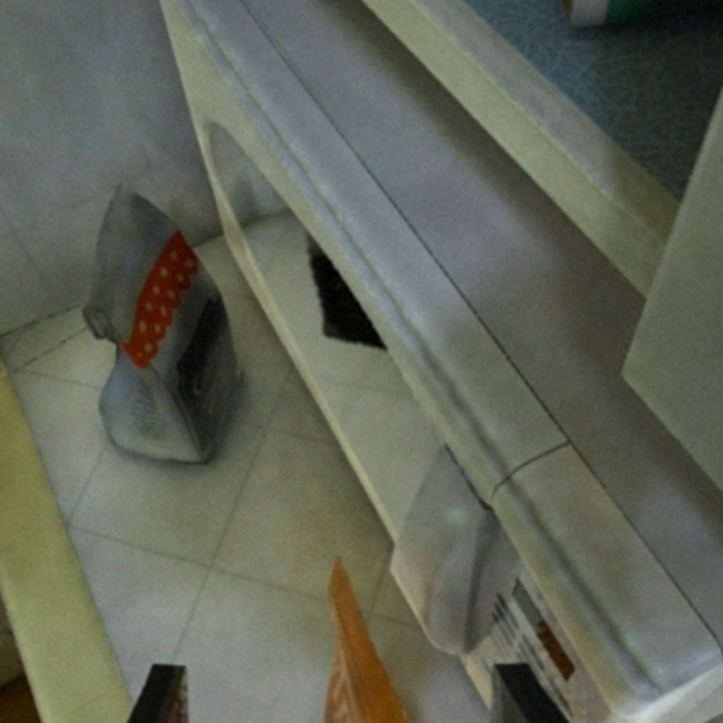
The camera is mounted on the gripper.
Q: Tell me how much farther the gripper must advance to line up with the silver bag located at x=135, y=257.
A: roughly 32.6 cm
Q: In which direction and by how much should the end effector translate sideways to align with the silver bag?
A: left by 10.5 cm
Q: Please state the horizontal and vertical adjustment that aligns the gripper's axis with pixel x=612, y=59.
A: right by 7.7 cm and up by 14.6 cm
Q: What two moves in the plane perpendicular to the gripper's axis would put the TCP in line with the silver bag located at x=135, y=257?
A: left by 10.5 cm and up by 10.4 cm
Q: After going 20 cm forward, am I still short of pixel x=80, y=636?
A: yep
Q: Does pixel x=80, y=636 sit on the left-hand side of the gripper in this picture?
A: yep
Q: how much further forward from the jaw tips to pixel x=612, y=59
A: roughly 7.5 cm
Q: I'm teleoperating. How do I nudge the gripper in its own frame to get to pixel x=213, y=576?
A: left by 6.8 cm, down by 9.7 cm and forward by 36.0 cm
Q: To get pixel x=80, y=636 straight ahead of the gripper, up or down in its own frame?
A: down
